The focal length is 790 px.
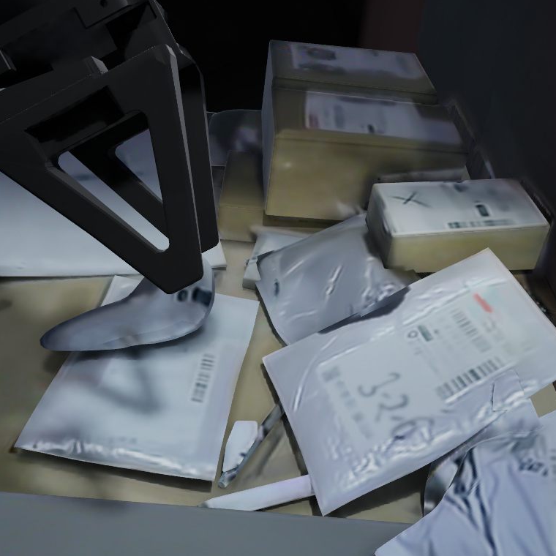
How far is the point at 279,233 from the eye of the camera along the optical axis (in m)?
0.70

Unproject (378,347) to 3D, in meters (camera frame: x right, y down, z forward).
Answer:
(0.068, 0.047, 0.532)

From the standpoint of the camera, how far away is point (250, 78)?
2.21 m

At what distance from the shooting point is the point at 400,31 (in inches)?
57.45

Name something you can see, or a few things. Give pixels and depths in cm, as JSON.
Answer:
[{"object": "labelled cardboard parcel", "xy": [304, 72], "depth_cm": 71.7}, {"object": "small cardboard parcel", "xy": [402, 230], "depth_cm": 58.5}]

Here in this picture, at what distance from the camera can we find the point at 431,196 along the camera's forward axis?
0.63m

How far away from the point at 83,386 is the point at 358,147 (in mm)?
291

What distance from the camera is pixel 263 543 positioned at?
42.0cm

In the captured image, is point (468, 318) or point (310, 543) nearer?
point (310, 543)

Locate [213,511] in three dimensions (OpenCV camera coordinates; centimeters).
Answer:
(-3.6, 12.9, 43.3)

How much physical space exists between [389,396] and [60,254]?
12.03 inches

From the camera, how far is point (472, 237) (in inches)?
23.40

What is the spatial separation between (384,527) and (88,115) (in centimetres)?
29.3

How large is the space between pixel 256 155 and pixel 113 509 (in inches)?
16.64

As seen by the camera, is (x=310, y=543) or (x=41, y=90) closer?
(x=41, y=90)

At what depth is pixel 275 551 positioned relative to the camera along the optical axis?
41.7cm

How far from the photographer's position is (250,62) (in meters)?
2.18

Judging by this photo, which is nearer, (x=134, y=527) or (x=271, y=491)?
(x=134, y=527)
